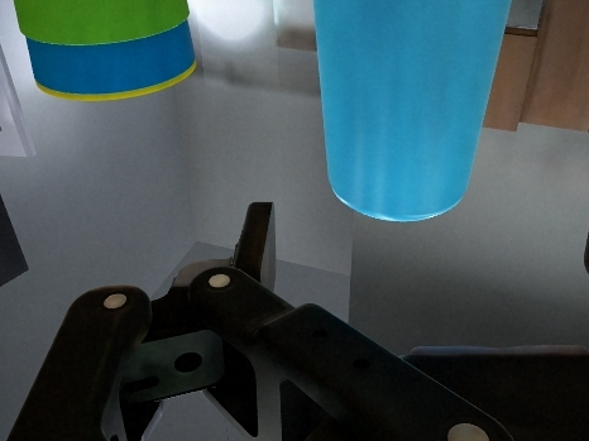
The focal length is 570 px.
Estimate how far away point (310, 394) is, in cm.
8.2
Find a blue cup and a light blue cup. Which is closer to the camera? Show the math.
Blue cup: at (82, 82), depth: about 28.9 cm
Light blue cup: at (424, 51), depth: about 16.7 cm
Compare the depths: 16.7 < 28.9
Closer: light blue cup
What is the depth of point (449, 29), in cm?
16.4
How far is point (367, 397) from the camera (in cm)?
7.5
